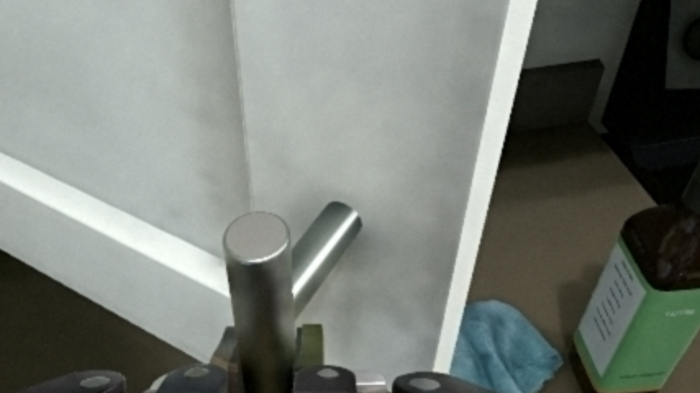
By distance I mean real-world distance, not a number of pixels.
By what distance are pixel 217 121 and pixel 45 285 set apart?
0.746 metres

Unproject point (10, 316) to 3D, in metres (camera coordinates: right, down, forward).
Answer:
(-0.400, 0.141, 0.792)

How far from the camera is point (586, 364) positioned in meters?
0.727

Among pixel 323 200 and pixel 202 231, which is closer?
pixel 323 200

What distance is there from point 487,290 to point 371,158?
72.7 cm

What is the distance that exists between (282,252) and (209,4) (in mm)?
63

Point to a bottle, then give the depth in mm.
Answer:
[671,305], 603 mm

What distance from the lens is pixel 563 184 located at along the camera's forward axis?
97.5 cm

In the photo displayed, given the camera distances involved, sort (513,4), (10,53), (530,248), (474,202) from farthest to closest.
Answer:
(530,248), (10,53), (474,202), (513,4)

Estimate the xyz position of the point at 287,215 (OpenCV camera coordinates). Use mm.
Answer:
(-16, 5, 171)

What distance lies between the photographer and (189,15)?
0.499 feet

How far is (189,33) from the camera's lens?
0.512 ft

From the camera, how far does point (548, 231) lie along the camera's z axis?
91.1 centimetres

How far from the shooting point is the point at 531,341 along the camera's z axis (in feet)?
2.588

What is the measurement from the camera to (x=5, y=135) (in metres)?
0.237

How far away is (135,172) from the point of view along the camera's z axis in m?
0.209

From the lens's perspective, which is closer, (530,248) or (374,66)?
(374,66)

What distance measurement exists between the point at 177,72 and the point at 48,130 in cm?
7.7
